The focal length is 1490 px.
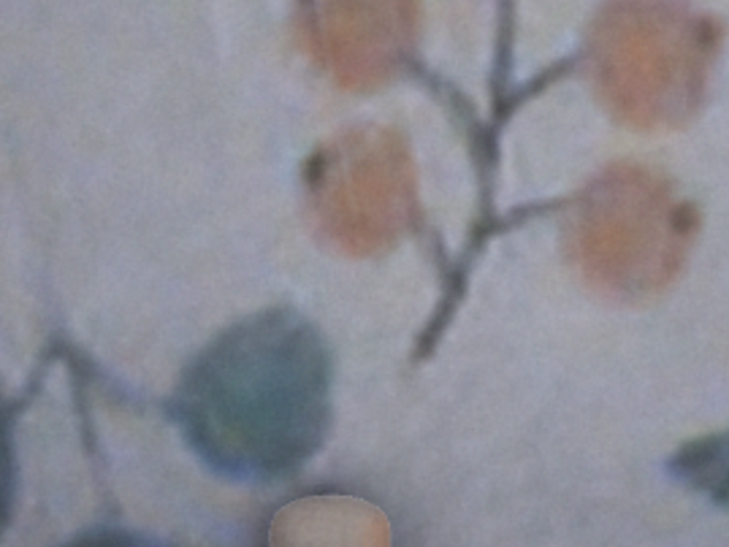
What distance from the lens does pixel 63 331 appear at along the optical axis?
0.664ft

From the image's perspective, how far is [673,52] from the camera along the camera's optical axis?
7.97 inches

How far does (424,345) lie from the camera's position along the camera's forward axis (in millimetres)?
204

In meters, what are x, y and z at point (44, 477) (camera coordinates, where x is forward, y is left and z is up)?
(0.203, 0.044, -0.028)

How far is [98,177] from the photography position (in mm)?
201

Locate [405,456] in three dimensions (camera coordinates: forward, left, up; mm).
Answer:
(203, -6, -25)

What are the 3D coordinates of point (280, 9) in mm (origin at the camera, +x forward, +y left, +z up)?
(202, 11, 35)

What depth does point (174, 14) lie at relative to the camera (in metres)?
0.202

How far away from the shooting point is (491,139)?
0.203m

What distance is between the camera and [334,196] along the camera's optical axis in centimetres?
20.3

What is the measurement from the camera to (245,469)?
0.203 meters

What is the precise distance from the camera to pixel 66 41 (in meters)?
0.201
